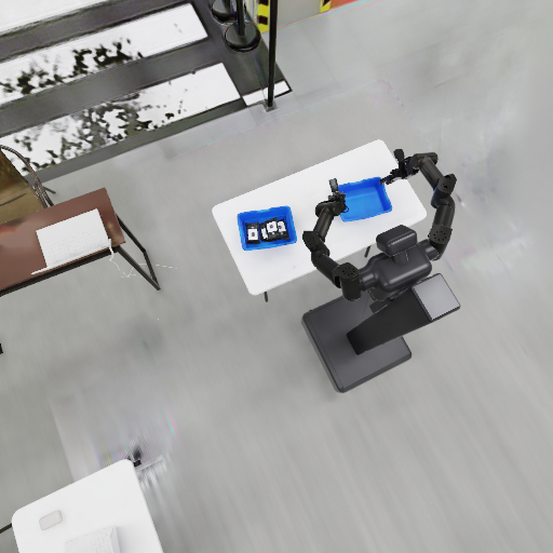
Compute the depth of the blue bin located at (255, 217) in camera coordinates. No need to be exact. Write numbers in words. -> Two hundred thirty-four centimetres
hey which is further back, the white table located at (104, 491) or the surface at (517, 376) -> The surface at (517, 376)
whether the surface at (387, 382) is farther from the viewer than the desk located at (22, 237) -> Yes
I need to know: is the surface at (393, 93) nearer the camera than the surface at (215, 394) is? -> No
Give the depth of the surface at (210, 153) relative to the camera. No need to be exact. Write numbers in words. -> Three hundred thirty-two centimetres
How far is the surface at (387, 382) from the surface at (393, 93)? No need to be exact. Write numbers in words. -> Two hundred fifty-four centimetres
Depth reading at the surface at (240, 466)? No need to be exact. Write numbers in words. -> Two hundred sixty-nine centimetres
How far do you reckon the desk located at (22, 237) is from the blue bin located at (255, 217)? No need to be exact. Write numbers in words. -> One hundred twenty-three centimetres
